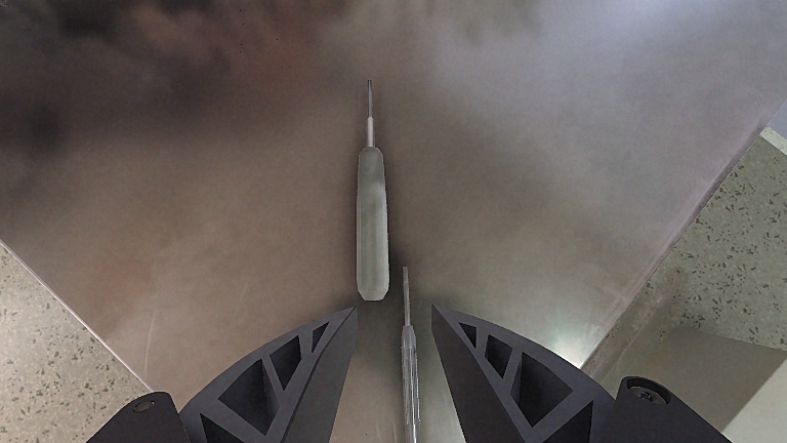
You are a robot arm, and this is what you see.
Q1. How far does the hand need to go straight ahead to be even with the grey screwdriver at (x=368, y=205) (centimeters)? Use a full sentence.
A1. For the fingertips to be even with the grey screwdriver at (x=368, y=205), the arm must advance 2.5 cm.

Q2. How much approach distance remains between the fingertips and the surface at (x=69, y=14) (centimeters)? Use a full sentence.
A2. The fingertips would draw even with the surface at (x=69, y=14) after a forward move of 7.3 cm.

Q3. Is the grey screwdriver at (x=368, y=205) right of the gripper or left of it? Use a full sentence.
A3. Horizontally, the grey screwdriver at (x=368, y=205) is offset from the gripper to the left.

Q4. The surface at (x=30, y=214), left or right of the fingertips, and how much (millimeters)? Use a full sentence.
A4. I need to move sideways to line up with the surface at (x=30, y=214), and the move is 165 mm left.

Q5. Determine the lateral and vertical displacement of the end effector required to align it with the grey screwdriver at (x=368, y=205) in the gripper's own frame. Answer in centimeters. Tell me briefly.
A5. You'd move 1.0 cm left and 4.4 cm up.

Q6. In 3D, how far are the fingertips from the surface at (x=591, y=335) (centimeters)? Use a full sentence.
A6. Measured at the fingertips, my distance to the surface at (x=591, y=335) is 8.9 cm.

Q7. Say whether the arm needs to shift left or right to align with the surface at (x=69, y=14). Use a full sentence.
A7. Relative to my fingers, the surface at (x=69, y=14) is on my left.

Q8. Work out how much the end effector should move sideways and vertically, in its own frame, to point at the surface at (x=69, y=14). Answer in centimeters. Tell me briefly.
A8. It's 16.0 cm left and 13.3 cm up.

